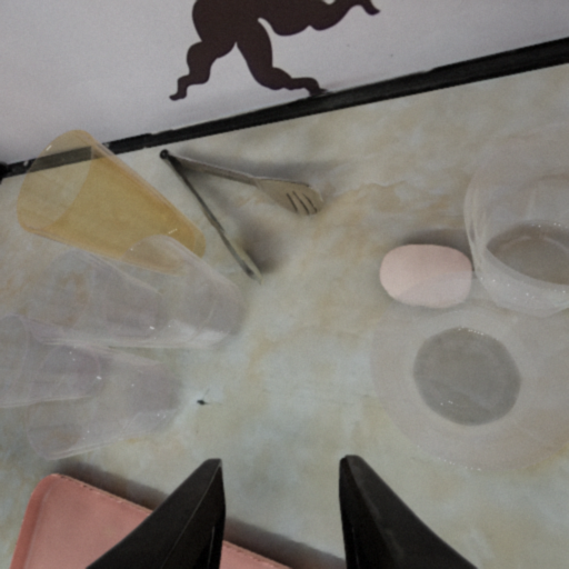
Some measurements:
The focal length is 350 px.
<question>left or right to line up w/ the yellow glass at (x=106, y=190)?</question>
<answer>Left</answer>
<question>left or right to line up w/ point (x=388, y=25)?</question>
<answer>Right</answer>
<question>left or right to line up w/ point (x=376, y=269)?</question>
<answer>Right</answer>
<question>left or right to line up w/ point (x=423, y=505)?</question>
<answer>Right</answer>
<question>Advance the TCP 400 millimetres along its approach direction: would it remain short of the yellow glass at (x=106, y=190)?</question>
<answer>No</answer>
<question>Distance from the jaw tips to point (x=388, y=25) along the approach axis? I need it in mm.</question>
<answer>277 millimetres</answer>
